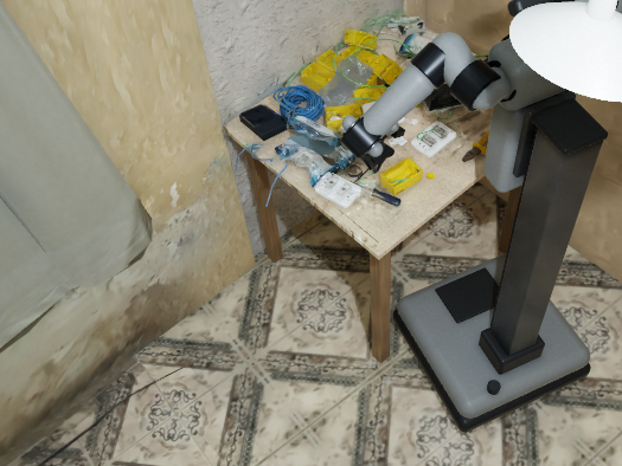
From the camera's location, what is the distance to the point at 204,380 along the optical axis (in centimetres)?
270.0

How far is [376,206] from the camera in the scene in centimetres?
216.6

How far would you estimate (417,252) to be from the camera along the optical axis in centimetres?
295.6

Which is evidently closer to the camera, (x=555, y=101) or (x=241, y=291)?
(x=555, y=101)

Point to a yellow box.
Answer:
(397, 170)

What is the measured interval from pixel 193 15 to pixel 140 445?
4.754 ft

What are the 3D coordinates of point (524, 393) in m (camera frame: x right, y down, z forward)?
(0.673, 0.507, 2.425)

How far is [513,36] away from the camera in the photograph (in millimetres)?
1135

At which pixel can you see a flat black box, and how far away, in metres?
(254, 117), 2.375 metres

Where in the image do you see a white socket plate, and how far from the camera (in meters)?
[424, 146], 2.274 meters

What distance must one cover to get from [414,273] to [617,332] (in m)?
0.74

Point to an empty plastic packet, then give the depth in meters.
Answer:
[358, 72], 2.411 meters

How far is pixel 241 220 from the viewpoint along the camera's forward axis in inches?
107.29

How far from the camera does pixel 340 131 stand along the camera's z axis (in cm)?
234.9

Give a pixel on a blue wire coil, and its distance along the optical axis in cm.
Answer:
[305, 95], 238.8 cm

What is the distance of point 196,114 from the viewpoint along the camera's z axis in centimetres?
223.7

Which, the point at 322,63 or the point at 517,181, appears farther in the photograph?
the point at 322,63

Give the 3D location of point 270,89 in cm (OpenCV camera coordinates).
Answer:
(-13.2, -46.9, 245.9)

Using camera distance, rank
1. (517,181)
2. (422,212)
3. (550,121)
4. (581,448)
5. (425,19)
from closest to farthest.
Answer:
1. (550,121)
2. (517,181)
3. (422,212)
4. (581,448)
5. (425,19)

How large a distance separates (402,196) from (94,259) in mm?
938

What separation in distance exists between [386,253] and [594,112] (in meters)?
0.84

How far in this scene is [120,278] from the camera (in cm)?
245.6
